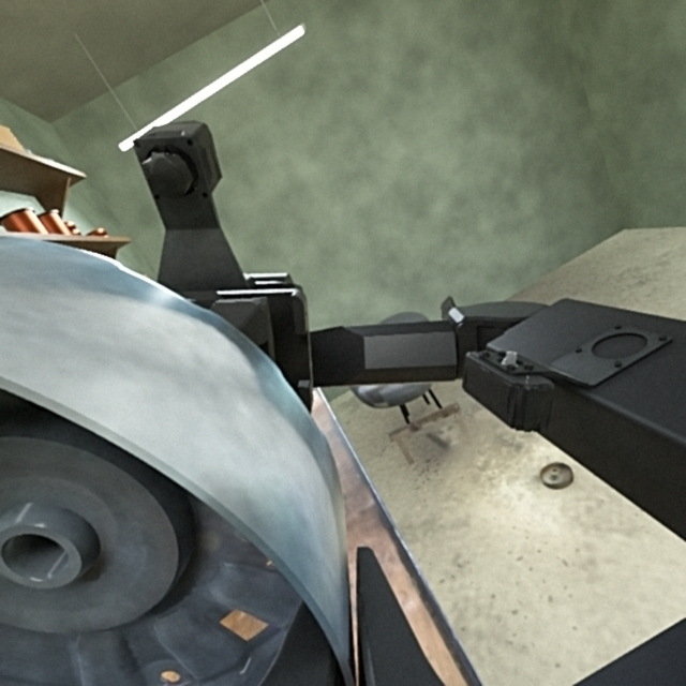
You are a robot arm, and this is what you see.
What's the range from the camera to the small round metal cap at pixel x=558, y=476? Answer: 1640 mm
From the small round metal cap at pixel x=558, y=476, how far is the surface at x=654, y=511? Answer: 1572 mm
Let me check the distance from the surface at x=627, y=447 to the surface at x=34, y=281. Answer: 356 mm
